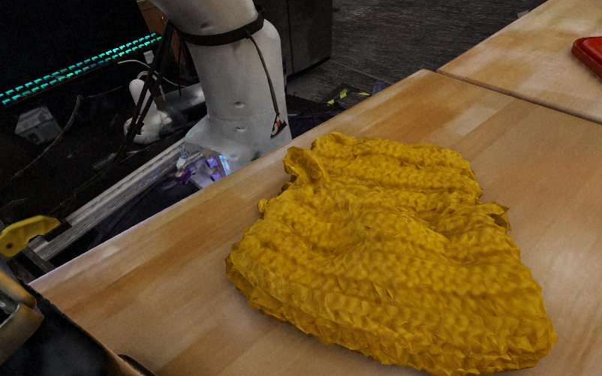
Q: What depth would a depth sensor at the camera report for the spot at (x=246, y=312), in cm? Use a full sentence.
A: Relative to the camera, the spot at (x=246, y=312) sits at a depth of 20.5 centimeters.
Q: Depth reading at the lit keyboard at pixel (x=64, y=76), in cm? Use a full sentence.
A: Along the camera's viewing axis, the lit keyboard at pixel (x=64, y=76) is 70.9 centimeters out.
Q: What distance separates the spot at (x=246, y=312) from the lit keyboard at pixel (x=64, y=76), in cm? Use a full sentence.
A: Measured in 3D, the distance from the spot at (x=246, y=312) to the lit keyboard at pixel (x=64, y=76) is 76.7 centimeters.
Q: I want to know how far the yellow knitted cloth at pixel (x=342, y=254) is from the camera. I need it in cm. Use a full sentence.
A: Measured from the camera, the yellow knitted cloth at pixel (x=342, y=254) is 19.5 centimeters away.
Q: Quick check: how far is the spot at (x=377, y=256) from the yellow knitted cloth at pixel (x=342, y=254), in cm? Use a full sentence.
A: Measured in 3D, the distance from the spot at (x=377, y=256) to the yellow knitted cloth at pixel (x=342, y=254) is 2.3 centimeters.
Q: What's the z-distance of the spot at (x=67, y=112) from the camera, in cm? Use a full sentence.
A: The distance between the lens and the spot at (x=67, y=112) is 73.1 centimeters.
